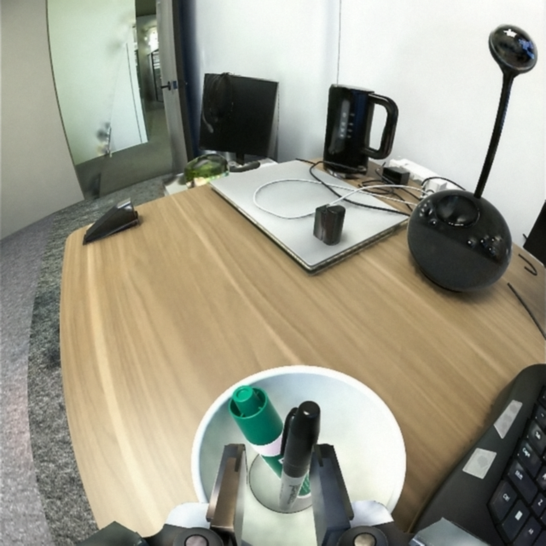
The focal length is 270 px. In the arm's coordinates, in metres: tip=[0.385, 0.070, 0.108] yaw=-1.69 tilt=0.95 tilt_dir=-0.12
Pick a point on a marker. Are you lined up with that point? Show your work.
Marker: at (294, 486)
Spot straight below the gripper: (276, 471)
Offset right in the image ≈ 0.008 m
Offset up in the image ≈ -0.010 m
Image right, in the arm's axes = (cos(yaw), sin(yaw)) = (cos(-1.69), sin(-1.69)) = (-0.119, -0.993)
Image up, in the arm's axes = (-sin(yaw), cos(yaw)) = (0.993, -0.119)
Move = offset right * image right + offset up * image up = 0.008 * (-0.119, -0.993) + (-0.010) * (0.993, -0.119) = (-0.011, -0.007) m
Goal = tip + move = (0.385, 0.070) + (-0.011, -0.007) = (0.374, 0.063) m
Distance to move = sqrt((-0.011)^2 + (-0.007)^2) = 0.013 m
Lined up (within 0.02 m)? 0.013 < 0.02, so yes
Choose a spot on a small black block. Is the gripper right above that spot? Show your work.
Small black block: at (326, 229)
Spot straight below the gripper: (276, 471)
Offset right in the image ≈ 0.064 m
Offset up in the image ≈ 0.262 m
Image right, in the arm's axes = (cos(yaw), sin(yaw)) = (cos(-1.69), sin(-1.69)) = (-0.119, -0.993)
Image up, in the arm's axes = (-sin(yaw), cos(yaw)) = (0.993, -0.119)
Move = offset right * image right + offset up * image up = 0.064 * (-0.119, -0.993) + 0.262 * (0.993, -0.119) = (0.253, -0.095) m
Goal = tip + move = (0.385, 0.070) + (0.253, -0.095) = (0.638, -0.025) m
Distance to move = sqrt(0.253^2 + (-0.095)^2) = 0.270 m
Lined up (within 0.02 m)? 0.270 >= 0.02, so no
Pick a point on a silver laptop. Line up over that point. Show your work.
Silver laptop: at (358, 217)
Spot straight below the gripper: (276, 471)
Offset right in the image ≈ 0.129 m
Offset up in the image ≈ 0.329 m
Image right, in the arm's axes = (cos(yaw), sin(yaw)) = (cos(-1.69), sin(-1.69)) = (-0.119, -0.993)
Image up, in the arm's axes = (-sin(yaw), cos(yaw)) = (0.993, -0.119)
Move = offset right * image right + offset up * image up = 0.129 * (-0.119, -0.993) + 0.329 * (0.993, -0.119) = (0.311, -0.167) m
Goal = tip + move = (0.385, 0.070) + (0.311, -0.167) = (0.696, -0.097) m
Distance to move = sqrt(0.311^2 + (-0.167)^2) = 0.353 m
Lined up to begin with (within 0.02 m)? 0.353 >= 0.02, so no
